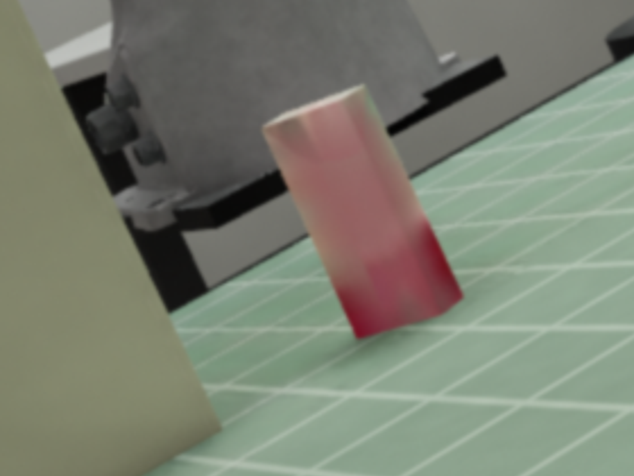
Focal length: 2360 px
camera to pixel (476, 62) distance pls
Answer in inches.
45.4 inches
Is pixel (207, 202) less than 25 inches away from where the picture was taken?
Nope
I want to know how far pixel (379, 53) is from the camera. Answer in inches.
44.2 inches
closer to camera: pixel (127, 200) or pixel (388, 289)?
Pixel (388, 289)
